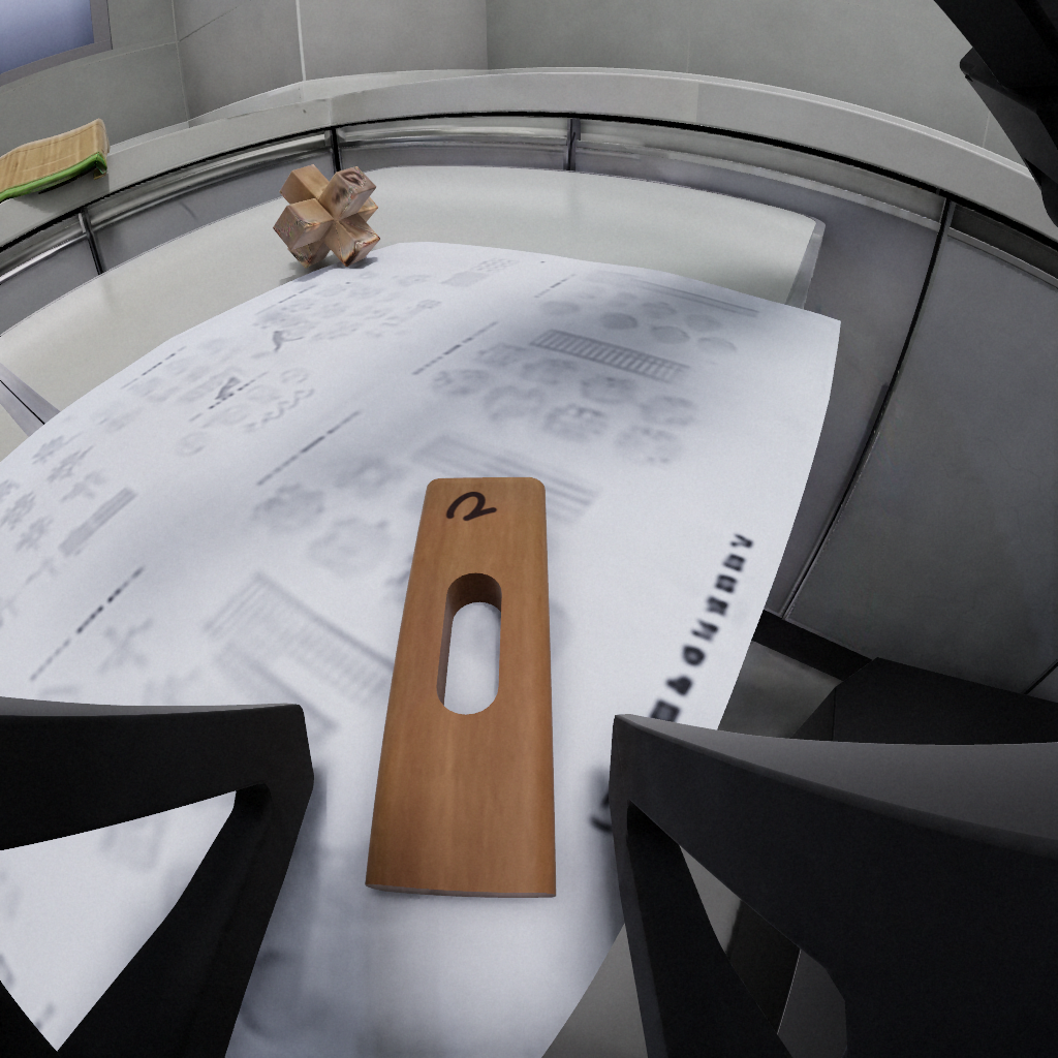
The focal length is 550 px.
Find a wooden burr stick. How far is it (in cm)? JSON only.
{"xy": [497, 808], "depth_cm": 7.5}
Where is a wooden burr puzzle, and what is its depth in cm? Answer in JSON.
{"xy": [310, 220], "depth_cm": 24.7}
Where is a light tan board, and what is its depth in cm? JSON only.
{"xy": [57, 172], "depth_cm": 35.5}
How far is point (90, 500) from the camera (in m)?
0.140
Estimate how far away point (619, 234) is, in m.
0.328
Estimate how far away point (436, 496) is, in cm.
12.3
